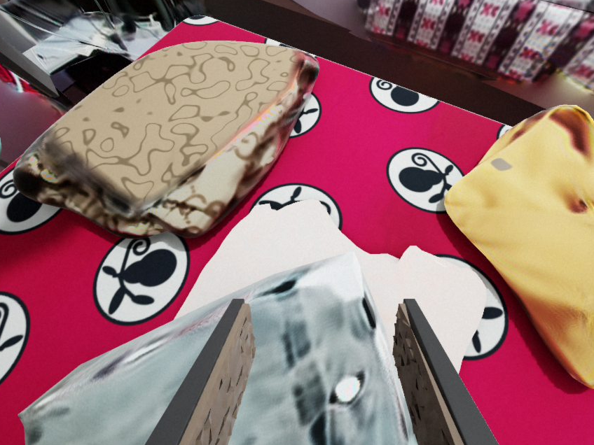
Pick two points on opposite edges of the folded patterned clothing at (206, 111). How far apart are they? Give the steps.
Actual size ≈ 37.5 cm
Edges: (84, 217), (283, 46)
Size in pixels = √((283 - 84)² + (217 - 46)²) = 262 px
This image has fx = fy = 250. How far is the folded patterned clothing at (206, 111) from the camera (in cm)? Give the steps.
Depth = focal length · actual size / size in pixels = 250 · 37.5 / 262 = 35.8 cm
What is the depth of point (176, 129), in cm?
34.5
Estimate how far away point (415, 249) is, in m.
0.300
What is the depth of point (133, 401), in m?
0.181
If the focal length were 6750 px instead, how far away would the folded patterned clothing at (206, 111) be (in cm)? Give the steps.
Depth = focal length · actual size / size in pixels = 6750 · 37.5 / 262 = 966.1 cm
